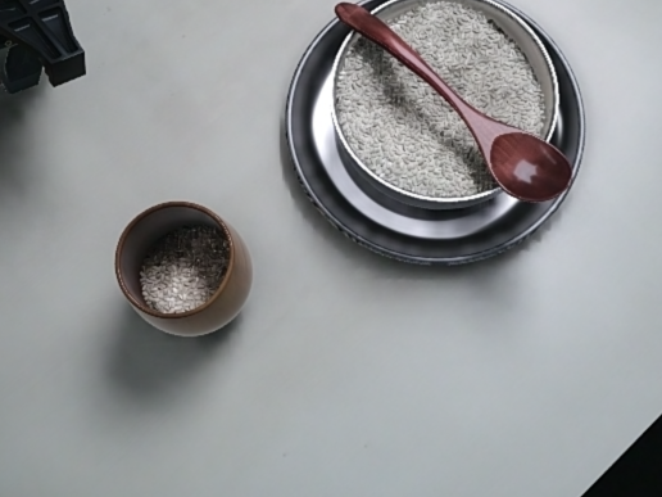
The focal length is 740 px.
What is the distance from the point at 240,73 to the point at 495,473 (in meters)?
0.312

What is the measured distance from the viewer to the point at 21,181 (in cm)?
50.1

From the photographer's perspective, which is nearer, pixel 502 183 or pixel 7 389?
pixel 502 183

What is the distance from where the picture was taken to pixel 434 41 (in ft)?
1.490

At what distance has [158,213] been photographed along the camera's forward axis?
1.378 feet

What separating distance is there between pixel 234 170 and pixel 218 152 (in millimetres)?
17

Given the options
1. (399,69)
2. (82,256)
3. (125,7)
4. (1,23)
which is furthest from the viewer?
(125,7)

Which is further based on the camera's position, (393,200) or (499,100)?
(393,200)

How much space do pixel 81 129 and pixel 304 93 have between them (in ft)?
0.509

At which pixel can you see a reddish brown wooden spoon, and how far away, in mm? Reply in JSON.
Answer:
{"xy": [527, 157], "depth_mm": 421}

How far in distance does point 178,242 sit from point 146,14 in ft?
0.594

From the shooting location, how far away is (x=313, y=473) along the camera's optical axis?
45.5 cm

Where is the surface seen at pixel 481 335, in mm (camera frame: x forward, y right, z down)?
(471, 96, 56)

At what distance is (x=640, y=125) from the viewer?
49.9 centimetres

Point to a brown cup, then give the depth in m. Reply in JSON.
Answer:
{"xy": [172, 260], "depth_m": 0.455}

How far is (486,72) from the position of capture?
1.495 ft

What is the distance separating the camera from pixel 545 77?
443 mm

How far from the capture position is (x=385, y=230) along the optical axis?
1.583 feet

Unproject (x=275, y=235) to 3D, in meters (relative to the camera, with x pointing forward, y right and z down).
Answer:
(0.488, -0.037, -0.009)
